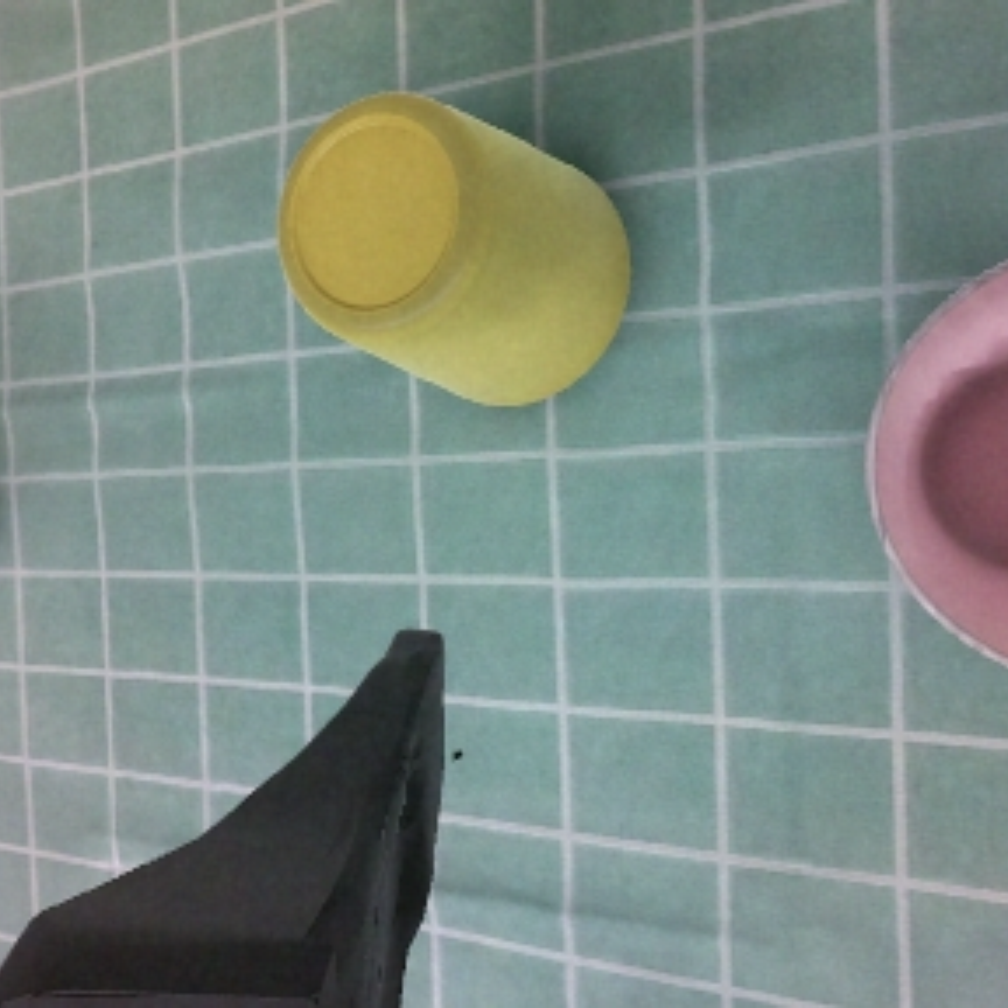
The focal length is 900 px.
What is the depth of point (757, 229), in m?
0.25
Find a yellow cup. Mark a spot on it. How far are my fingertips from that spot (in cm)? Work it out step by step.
Where the fingertips would meet: at (828, 693), depth ~ 12.1 cm
Yellow cup: at (400, 173), depth ~ 20.1 cm
Forward = object depth - fingertip depth = 20.1 - 12.1 = 8.0 cm
Right of the fingertips ~ -6.4 cm
Down from the fingertips ~ -9.9 cm
Total distance = sqrt(forward**2 + right**2 + down**2) = sqrt(8.0**2 + (-6.4)**2 + (-9.9)**2) = 14.2 cm
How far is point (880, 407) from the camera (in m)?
0.16
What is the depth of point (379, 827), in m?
0.07
